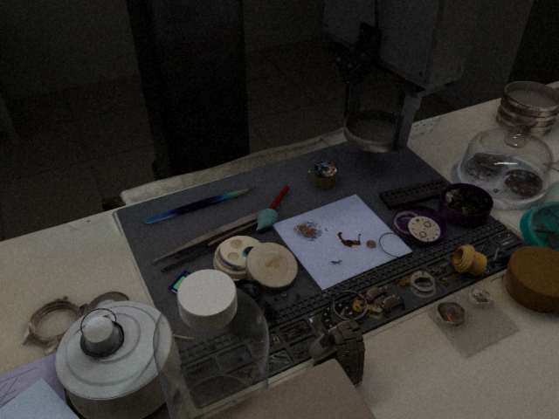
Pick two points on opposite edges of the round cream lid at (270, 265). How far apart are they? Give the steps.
Physical span ≈ 4.6 cm
Opposite edges: (250, 250), (292, 281)
Apparent span = sqrt((292 - 250)^2 + (281 - 250)^2) = 52 px
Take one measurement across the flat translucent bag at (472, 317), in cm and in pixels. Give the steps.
Physical span ≈ 5.2 cm
Opposite edges: (452, 294), (493, 342)
Apparent span = sqrt((493 - 452)^2 + (342 - 294)^2) = 63 px
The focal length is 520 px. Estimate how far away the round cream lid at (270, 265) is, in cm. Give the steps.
Distance = focal length * physical span / apparent span = 520 * 4.6 / 52 = 46.0 cm
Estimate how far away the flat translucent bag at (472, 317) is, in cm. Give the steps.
Distance = focal length * physical span / apparent span = 520 * 5.2 / 63 = 42.9 cm
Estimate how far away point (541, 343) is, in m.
0.41
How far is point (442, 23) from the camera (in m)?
0.40
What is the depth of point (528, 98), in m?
0.65
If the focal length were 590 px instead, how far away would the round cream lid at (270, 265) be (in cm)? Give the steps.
Distance = focal length * physical span / apparent span = 590 * 4.6 / 52 = 52.2 cm
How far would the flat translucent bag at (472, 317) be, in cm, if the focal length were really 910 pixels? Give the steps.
Distance = focal length * physical span / apparent span = 910 * 5.2 / 63 = 75.1 cm
